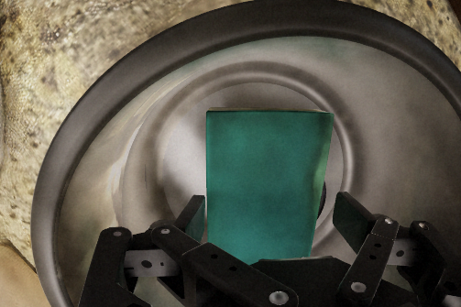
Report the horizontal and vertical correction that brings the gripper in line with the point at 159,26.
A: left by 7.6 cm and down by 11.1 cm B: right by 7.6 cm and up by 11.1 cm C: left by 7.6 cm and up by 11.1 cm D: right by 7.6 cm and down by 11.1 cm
C
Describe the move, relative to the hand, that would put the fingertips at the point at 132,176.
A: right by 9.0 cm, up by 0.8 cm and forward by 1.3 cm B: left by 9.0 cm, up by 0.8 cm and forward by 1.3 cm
B
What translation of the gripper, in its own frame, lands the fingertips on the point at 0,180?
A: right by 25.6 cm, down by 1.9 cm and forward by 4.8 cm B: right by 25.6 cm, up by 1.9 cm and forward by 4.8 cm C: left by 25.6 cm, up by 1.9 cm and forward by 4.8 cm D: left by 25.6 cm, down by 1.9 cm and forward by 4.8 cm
D
